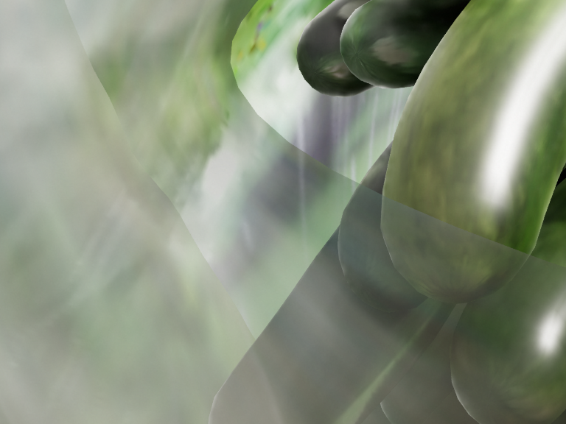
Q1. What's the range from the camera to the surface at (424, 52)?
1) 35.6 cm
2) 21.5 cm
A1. 2) 21.5 cm

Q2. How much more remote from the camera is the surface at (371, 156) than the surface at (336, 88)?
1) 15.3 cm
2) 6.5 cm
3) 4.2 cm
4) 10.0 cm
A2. 1) 15.3 cm

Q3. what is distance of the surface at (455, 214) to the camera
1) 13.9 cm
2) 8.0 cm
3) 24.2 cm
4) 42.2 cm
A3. 1) 13.9 cm

